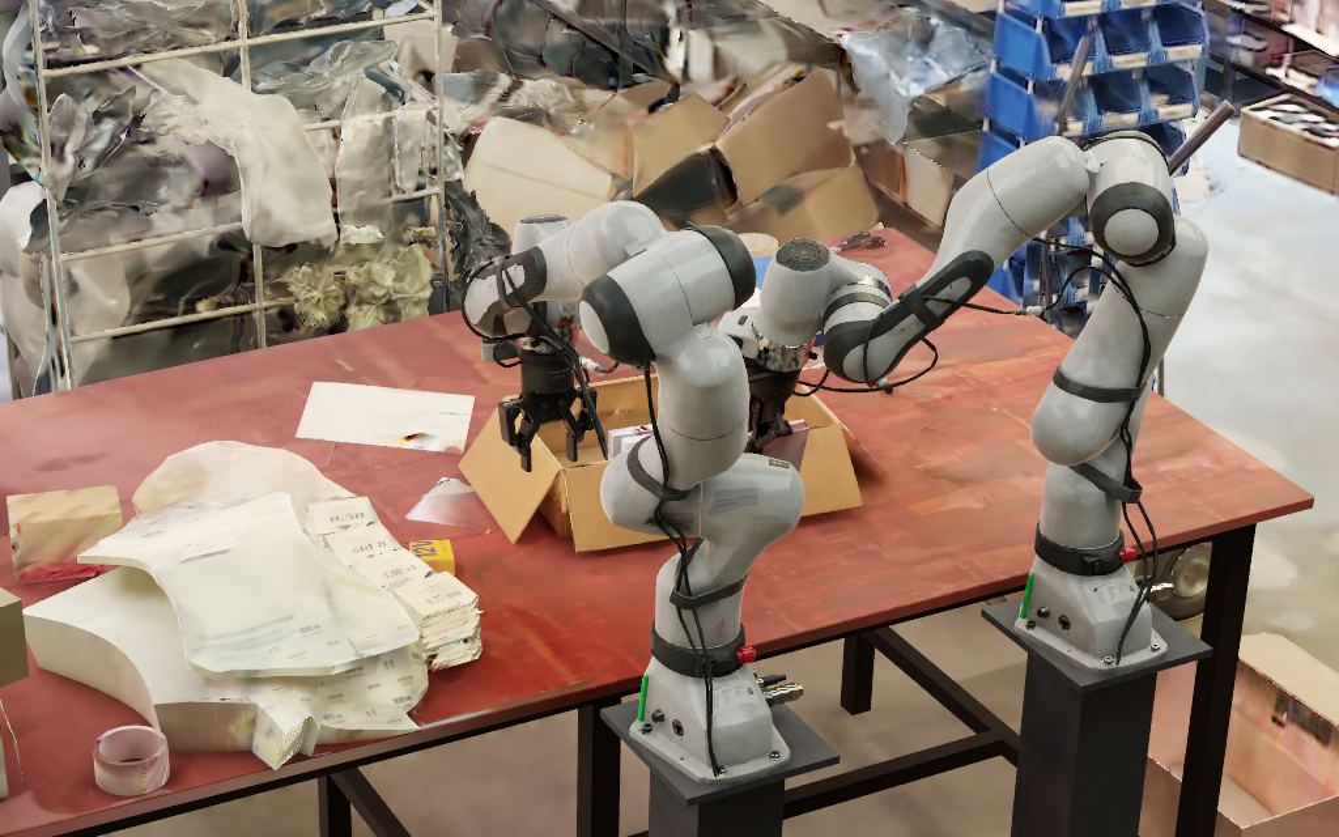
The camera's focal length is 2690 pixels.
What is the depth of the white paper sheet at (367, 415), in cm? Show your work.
Real size ≈ 27.3 cm
Edges: (304, 409), (469, 425)
Size in pixels = √((469 - 304)² + (425 - 409)²) = 166 px
Depth = focal length · real size / size in pixels = 2690 · 27.3 / 166 = 442.4 cm
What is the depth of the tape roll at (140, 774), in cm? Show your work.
Real size ≈ 9.1 cm
Edges: (94, 763), (168, 758)
Size in pixels = √((168 - 94)² + (763 - 758)²) = 74 px
Depth = focal length · real size / size in pixels = 2690 · 9.1 / 74 = 330.8 cm
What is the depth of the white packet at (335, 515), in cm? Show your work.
Real size ≈ 9.0 cm
Edges: (311, 519), (373, 511)
Size in pixels = √((373 - 311)² + (519 - 511)²) = 63 px
Depth = focal length · real size / size in pixels = 2690 · 9.0 / 63 = 384.3 cm
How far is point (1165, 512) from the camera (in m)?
4.123
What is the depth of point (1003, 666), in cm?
560.6
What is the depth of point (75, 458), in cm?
419.3
